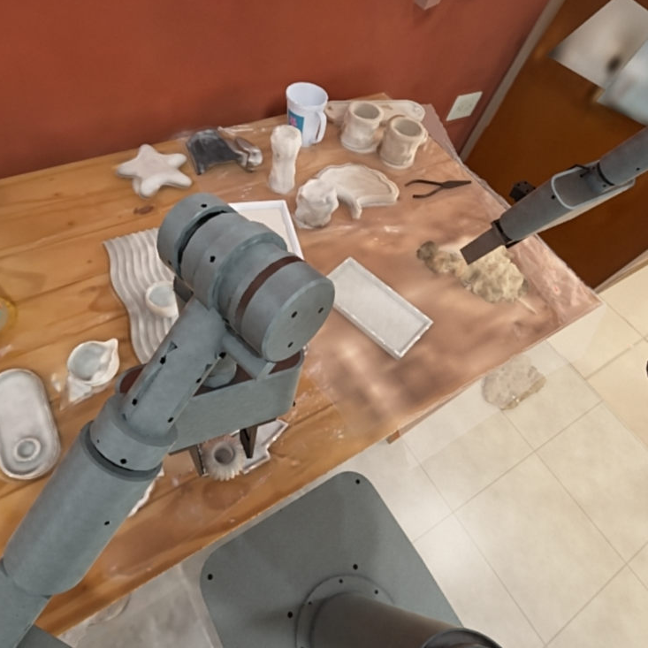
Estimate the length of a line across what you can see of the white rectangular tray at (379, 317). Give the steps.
True span: about 18.9 cm
Opposite edges: (331, 271), (415, 341)
Span in the image = sqrt((415 - 331)^2 + (341 - 271)^2) = 109 px
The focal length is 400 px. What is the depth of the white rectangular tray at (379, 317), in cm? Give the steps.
Distance = focal length * true span / span in the image = 400 * 18.9 / 109 = 69.4 cm
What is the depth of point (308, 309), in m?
0.196
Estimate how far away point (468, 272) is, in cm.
75.1
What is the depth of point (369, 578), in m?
0.968
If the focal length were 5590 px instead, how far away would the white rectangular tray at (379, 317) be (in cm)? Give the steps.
Distance = focal length * true span / span in the image = 5590 * 18.9 / 109 = 969.3 cm
